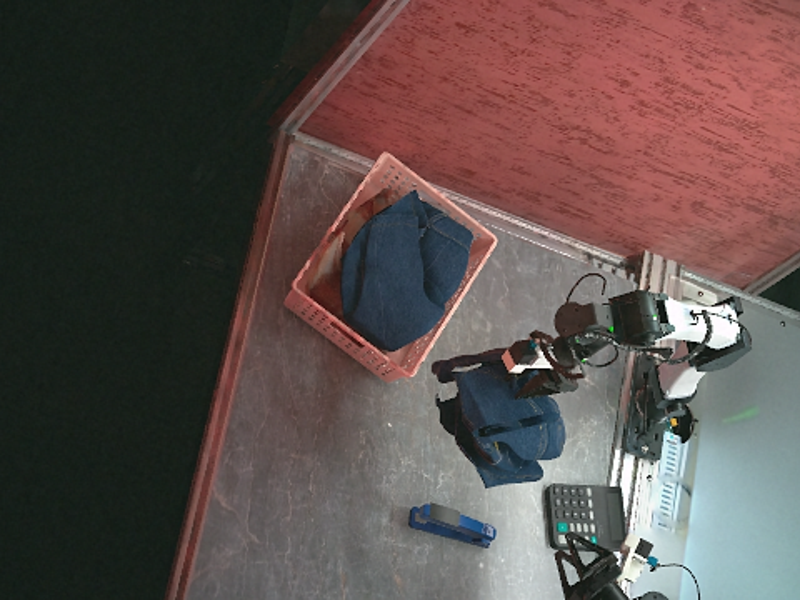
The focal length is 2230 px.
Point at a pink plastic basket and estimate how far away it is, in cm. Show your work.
Position in the image: (387, 365)
Edge pixels: (330, 228), (453, 312)
Apparent span = √((453 − 330)² + (312 − 228)²) = 149 px
Actual span ≈ 26.6 cm
Depth = focal length × actual span / apparent span = 2230 × 26.6 / 149 = 398.1 cm
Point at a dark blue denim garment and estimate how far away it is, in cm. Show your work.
Position in the image: (487, 434)
Edge pixels: (485, 351), (515, 483)
Apparent span = √((515 − 485)² + (483 − 351)²) = 135 px
Actual span ≈ 21.8 cm
Depth = focal length × actual span / apparent span = 2230 × 21.8 / 135 = 360.1 cm
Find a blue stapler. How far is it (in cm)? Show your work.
Position in the image: (475, 529)
Edge pixels: (410, 512), (496, 536)
Apparent span = √((496 − 410)² + (536 − 512)²) = 89 px
Actual span ≈ 15.4 cm
Depth = focal length × actual span / apparent span = 2230 × 15.4 / 89 = 385.9 cm
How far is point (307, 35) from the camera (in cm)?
399.6
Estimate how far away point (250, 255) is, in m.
3.842
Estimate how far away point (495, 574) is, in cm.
380.5
